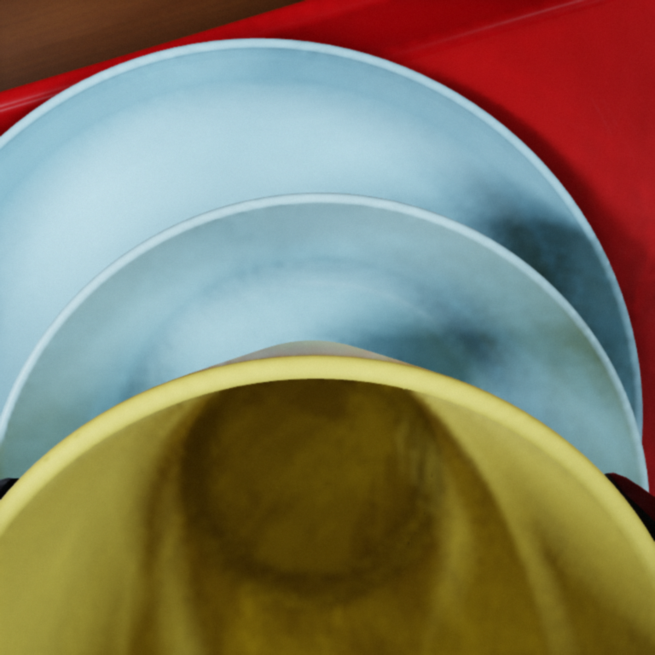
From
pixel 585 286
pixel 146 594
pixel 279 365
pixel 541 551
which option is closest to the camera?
pixel 279 365

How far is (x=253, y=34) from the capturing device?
0.570ft

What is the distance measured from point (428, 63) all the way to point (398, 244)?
73mm

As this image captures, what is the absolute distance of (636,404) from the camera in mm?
174

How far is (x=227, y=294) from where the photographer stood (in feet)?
0.547

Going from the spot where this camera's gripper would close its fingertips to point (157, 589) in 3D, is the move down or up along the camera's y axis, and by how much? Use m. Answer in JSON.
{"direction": "down", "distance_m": 0.020}

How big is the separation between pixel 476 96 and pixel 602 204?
45mm

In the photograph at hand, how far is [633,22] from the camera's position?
19.0cm

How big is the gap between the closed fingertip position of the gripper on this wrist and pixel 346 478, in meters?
0.056

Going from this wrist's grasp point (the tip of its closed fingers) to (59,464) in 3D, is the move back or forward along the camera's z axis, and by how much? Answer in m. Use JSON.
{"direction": "back", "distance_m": 0.030}

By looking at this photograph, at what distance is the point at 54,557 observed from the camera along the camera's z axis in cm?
8.8

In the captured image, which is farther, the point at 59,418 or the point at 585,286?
the point at 585,286

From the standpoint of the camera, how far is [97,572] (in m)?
0.105

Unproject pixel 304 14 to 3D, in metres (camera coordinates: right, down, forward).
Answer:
(-0.005, -0.076, 0.173)

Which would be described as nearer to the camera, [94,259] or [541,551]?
[541,551]

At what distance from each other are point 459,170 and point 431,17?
0.039 metres

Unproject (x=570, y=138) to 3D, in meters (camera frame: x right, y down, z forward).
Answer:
(0.065, -0.051, 0.192)

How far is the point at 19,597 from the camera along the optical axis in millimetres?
81

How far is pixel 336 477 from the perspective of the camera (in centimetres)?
15.0

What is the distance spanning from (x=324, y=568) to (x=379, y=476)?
0.076 ft

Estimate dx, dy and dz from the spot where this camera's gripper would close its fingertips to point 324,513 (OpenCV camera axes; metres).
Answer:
(0.001, 0.014, 0.057)

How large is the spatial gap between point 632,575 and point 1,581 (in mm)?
65

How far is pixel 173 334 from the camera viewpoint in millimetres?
167

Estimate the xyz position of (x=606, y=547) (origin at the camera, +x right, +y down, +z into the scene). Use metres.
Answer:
(0.030, 0.023, 0.076)

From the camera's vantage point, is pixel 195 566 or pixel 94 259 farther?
pixel 94 259

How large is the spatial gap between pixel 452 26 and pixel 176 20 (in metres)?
0.073

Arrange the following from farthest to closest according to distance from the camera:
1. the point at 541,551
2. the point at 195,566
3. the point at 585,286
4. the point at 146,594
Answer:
the point at 585,286
the point at 195,566
the point at 146,594
the point at 541,551
